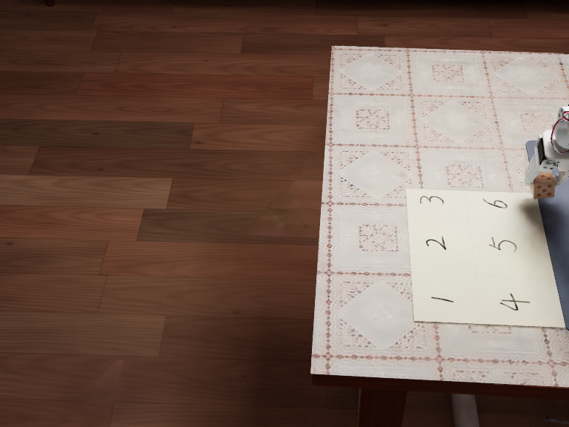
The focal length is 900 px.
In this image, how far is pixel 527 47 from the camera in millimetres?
3036

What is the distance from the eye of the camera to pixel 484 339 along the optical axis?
3.635 feet

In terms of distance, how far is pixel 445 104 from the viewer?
1.486 meters

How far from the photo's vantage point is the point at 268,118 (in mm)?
2736

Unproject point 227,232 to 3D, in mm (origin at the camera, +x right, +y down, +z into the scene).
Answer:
(-151, 50, 2357)

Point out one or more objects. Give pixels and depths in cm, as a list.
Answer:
- numbered paper sheet (481, 270): 119.3 cm

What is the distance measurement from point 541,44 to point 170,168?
137.1 cm

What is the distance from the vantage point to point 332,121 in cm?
145.0

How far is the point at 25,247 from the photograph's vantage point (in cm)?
231.8

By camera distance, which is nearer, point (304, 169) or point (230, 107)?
point (304, 169)

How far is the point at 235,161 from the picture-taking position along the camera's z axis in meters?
2.582

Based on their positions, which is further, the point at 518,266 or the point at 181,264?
the point at 181,264

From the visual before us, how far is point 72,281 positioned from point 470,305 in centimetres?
132.4

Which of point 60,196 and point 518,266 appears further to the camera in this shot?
point 60,196

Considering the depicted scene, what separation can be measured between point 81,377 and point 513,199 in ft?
3.685

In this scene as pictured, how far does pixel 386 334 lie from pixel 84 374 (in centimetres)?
108.5

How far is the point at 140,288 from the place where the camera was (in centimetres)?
220.8

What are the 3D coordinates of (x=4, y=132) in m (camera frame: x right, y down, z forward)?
(-0.841, -0.244, 2.691)
